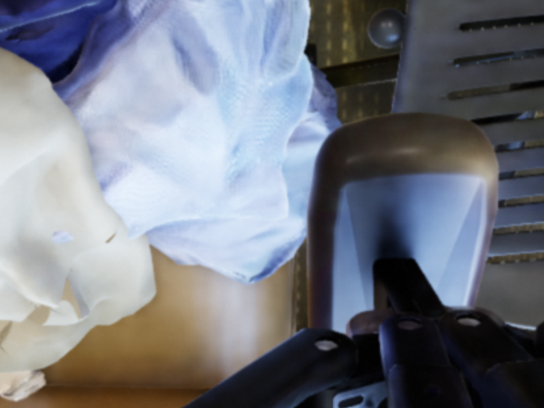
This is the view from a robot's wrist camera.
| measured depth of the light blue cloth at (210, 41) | 38 centimeters |
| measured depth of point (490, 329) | 12 centimeters |
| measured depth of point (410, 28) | 42 centimeters |
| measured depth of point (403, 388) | 10 centimeters |
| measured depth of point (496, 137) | 48 centimeters |
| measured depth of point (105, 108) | 40 centimeters |
